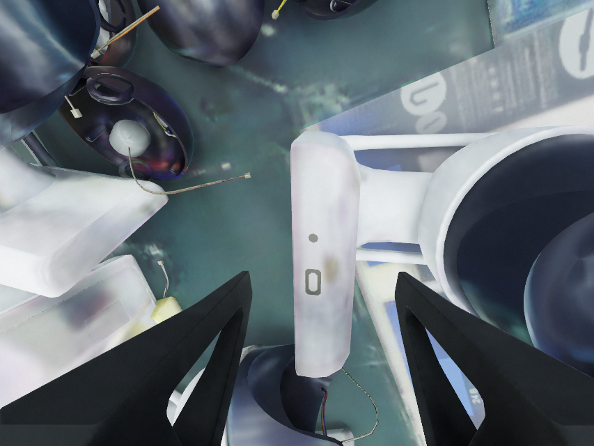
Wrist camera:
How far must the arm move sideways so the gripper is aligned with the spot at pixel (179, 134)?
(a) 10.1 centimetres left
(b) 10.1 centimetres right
(a)
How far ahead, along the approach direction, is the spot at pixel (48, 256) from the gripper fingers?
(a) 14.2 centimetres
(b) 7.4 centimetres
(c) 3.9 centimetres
(c)
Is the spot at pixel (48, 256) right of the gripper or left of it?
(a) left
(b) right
(a)
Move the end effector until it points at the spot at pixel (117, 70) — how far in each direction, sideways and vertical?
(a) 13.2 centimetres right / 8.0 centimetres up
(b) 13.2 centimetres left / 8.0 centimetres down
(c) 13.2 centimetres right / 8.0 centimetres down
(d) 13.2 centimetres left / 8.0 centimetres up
(d)
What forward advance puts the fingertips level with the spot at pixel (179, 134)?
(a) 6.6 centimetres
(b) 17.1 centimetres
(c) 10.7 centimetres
(c)
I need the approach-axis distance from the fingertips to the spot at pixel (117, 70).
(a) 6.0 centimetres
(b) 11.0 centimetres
(b)
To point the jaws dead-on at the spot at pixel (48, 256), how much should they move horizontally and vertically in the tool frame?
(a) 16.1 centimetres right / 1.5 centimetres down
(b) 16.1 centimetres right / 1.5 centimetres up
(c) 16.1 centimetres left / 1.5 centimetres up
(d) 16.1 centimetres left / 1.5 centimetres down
(d)
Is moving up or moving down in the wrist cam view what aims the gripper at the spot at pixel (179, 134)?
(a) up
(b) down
(a)
